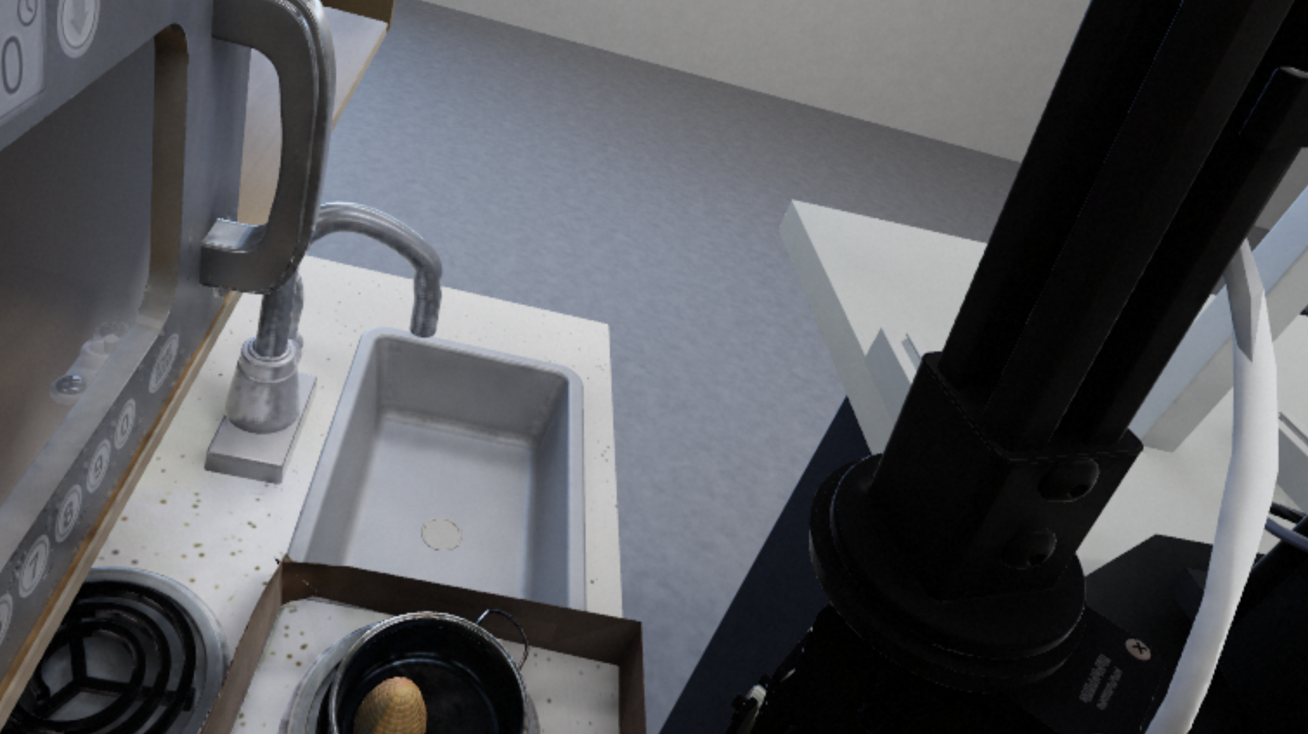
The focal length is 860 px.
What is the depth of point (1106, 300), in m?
0.11
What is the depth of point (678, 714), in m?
0.81
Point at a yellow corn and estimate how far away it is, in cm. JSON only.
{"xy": [385, 721], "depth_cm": 40.3}
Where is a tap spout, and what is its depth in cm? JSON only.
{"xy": [347, 212], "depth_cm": 50.5}
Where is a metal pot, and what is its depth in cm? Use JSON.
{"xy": [468, 658], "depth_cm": 46.3}
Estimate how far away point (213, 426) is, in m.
0.58
